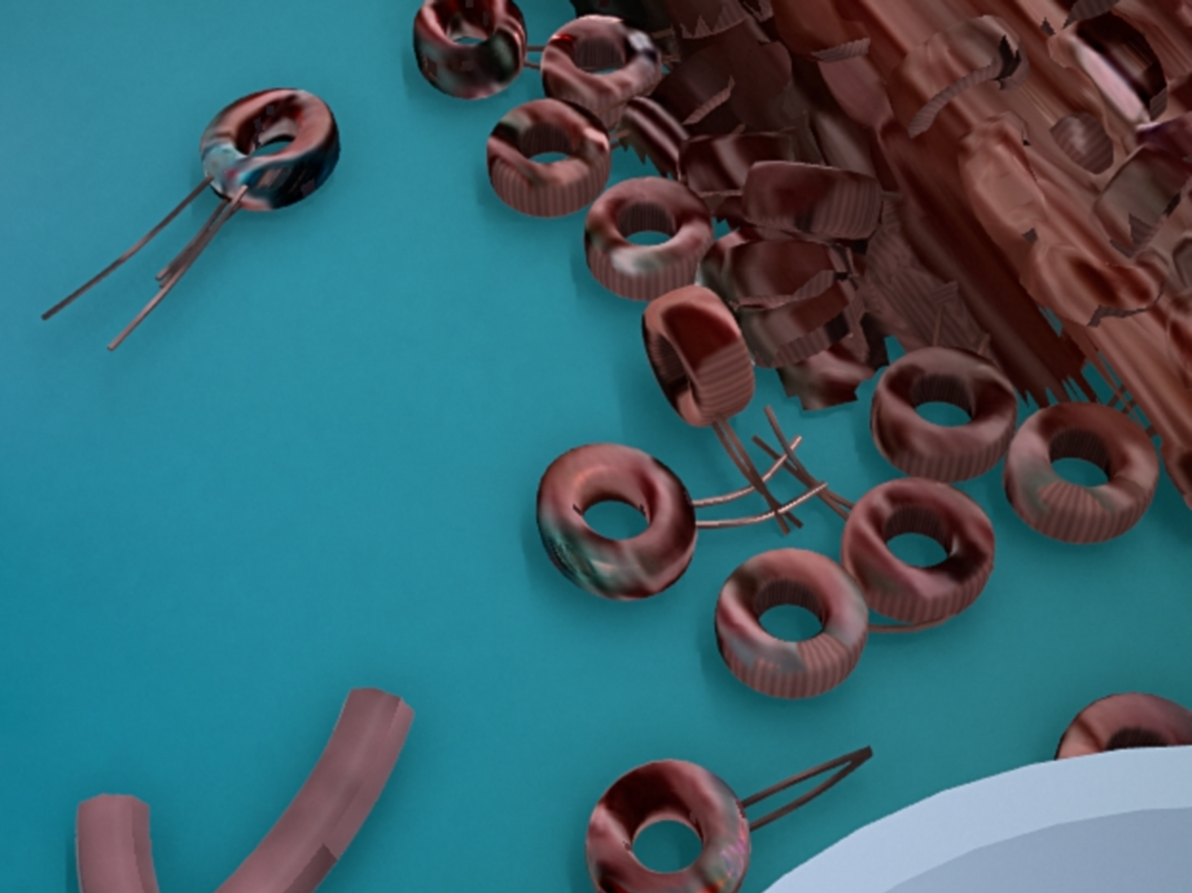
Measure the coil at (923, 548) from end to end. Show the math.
Actual span ≈ 2.7 cm
Endpoints: (841, 560), (994, 538)
Span in pixels = √((994 - 841)² + (560 - 538)²) = 155 px
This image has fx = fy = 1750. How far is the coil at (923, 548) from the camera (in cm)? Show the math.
Depth = focal length · actual span / span in pixels = 1750 · 2.7 / 155 = 30.5 cm
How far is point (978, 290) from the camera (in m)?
0.337
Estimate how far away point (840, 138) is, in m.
0.356
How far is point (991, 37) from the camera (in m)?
0.319
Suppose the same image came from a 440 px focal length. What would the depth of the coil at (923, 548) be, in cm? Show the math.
Depth = focal length · actual span / span in pixels = 440 · 2.7 / 155 = 7.7 cm
